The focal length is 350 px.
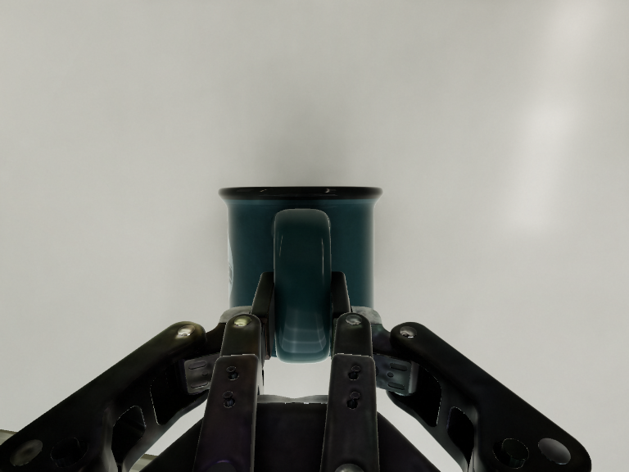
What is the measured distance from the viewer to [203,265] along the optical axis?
0.284 m

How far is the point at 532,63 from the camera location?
0.271 meters

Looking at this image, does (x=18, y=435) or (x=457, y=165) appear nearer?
(x=18, y=435)

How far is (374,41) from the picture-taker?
271 millimetres

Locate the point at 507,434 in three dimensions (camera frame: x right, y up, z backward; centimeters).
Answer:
(4.5, -4.6, -8.2)

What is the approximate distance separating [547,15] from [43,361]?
0.483m

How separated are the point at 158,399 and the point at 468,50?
0.988 ft

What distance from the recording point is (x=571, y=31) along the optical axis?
0.269 meters

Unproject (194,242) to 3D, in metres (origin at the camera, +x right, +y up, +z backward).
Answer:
(-0.096, -0.005, -0.283)

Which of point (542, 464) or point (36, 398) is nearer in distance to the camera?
point (542, 464)

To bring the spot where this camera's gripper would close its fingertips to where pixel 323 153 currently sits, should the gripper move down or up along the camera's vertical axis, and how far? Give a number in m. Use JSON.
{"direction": "up", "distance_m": 0.090}

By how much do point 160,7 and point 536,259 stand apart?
353 millimetres

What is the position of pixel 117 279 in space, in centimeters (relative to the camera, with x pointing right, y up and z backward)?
(-15.9, -3.5, -28.5)

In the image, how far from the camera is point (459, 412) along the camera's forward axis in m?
0.103

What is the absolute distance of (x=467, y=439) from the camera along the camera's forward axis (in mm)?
102

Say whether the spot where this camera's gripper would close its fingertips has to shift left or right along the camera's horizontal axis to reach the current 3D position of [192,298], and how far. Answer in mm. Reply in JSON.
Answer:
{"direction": "left", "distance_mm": 93}

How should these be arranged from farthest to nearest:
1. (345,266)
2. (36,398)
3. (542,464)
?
(36,398)
(345,266)
(542,464)

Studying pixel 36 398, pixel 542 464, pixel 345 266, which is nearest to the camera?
pixel 542 464

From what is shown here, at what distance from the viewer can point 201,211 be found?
11.06 inches

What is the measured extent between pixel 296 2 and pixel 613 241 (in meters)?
0.310

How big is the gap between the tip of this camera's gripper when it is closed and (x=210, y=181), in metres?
0.151

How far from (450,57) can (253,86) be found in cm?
15.3

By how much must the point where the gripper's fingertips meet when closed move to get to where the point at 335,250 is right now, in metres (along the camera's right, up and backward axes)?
(0.016, 0.018, -0.019)

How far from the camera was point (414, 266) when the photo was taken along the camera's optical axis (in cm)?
28.3

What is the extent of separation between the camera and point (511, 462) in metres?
0.077

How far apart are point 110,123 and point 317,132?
6.37 inches
